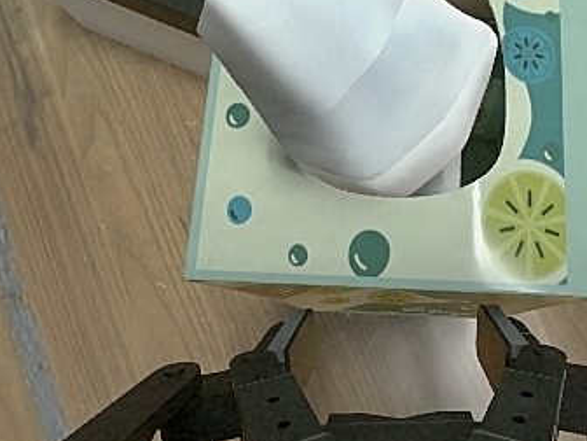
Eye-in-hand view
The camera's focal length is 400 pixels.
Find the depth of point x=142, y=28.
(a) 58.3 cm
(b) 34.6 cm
(b)
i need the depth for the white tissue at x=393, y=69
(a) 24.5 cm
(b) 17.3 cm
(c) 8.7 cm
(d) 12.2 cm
(c)
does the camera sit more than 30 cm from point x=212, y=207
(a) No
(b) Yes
(a)
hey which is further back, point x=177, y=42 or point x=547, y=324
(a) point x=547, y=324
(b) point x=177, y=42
(b)
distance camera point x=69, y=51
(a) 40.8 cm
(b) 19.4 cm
(a)
